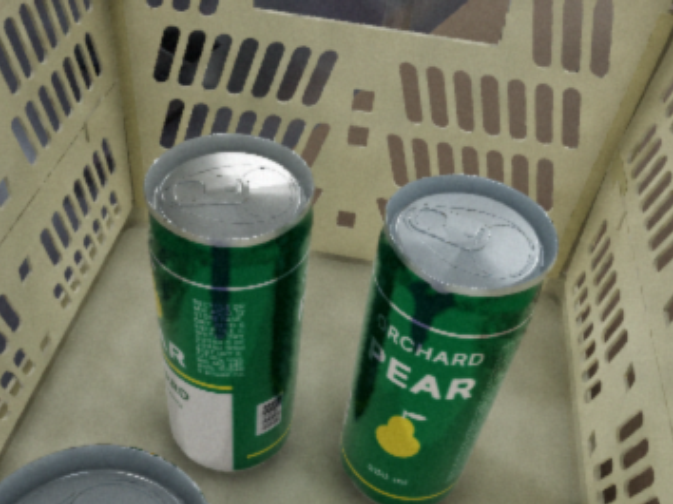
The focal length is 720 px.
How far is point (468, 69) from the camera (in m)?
0.302
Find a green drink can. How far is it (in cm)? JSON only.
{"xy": [219, 208], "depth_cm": 21.8}
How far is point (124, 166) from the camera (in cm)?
36.8
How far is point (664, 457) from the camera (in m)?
0.224
